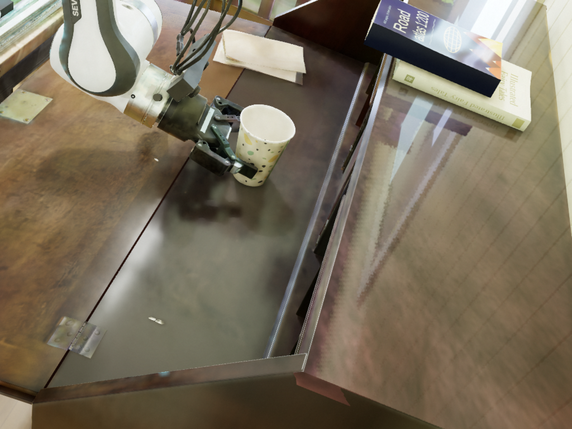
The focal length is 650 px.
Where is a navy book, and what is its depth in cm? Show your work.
Position in the image: (474, 57)
Edge pixels: (372, 18), (501, 72)
Size in pixels = sqrt((501 - 372)**2 + (72 - 18)**2) = 140 px
Real size ~ 19.4 cm
Distance from the camera = focal length * real size / size in pixels = 650 * 19.4 / 140 = 90.1 cm
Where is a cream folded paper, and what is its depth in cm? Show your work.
Position in the image: (271, 61)
Edge pixels: (219, 43), (304, 66)
Size in pixels = sqrt((304 - 219)**2 + (66 - 43)**2) = 88 px
Real size ~ 18.2 cm
Distance from the camera = focal length * real size / size in pixels = 650 * 18.2 / 88 = 134.4 cm
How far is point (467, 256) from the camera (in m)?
0.695
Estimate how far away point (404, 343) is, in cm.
58.9
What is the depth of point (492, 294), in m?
0.666
